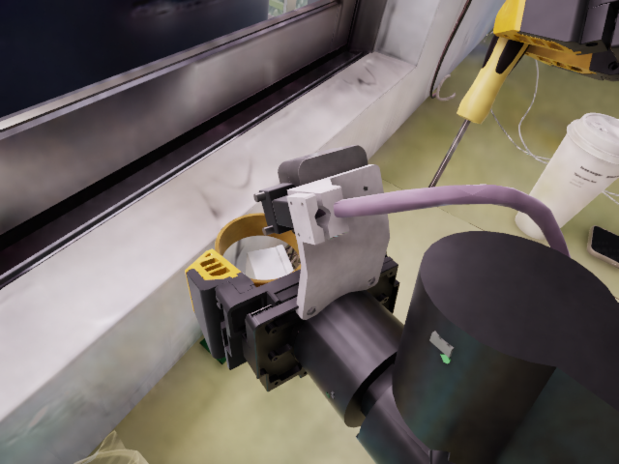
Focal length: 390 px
- How far from the camera would you say the yellow screwdriver @ (476, 111) is? (Unit: millimeters)
- Somewhere near 300mm.
- Is it more than 1000mm from the camera to the white paper cup @ (571, 188)? Yes or no?
- no
- How far would I have to move to get from the spot at pixel (357, 120) to the yellow screwdriver @ (476, 111) in a straight line? (Unit: millimeters)
- That's roughly 226mm.
- Under 300mm from the camera, the black phone @ (606, 250)? Yes or no?
- no
